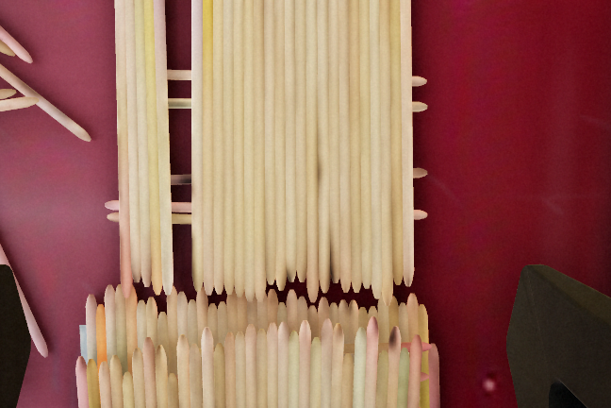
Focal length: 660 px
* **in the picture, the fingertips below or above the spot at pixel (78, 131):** below
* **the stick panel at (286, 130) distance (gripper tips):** 0.040 meters
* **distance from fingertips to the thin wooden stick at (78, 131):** 0.055 meters
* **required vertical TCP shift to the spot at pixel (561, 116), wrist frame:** 0.007 meters up
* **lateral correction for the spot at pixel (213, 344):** 0.011 meters to the left
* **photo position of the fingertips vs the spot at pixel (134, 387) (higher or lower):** higher
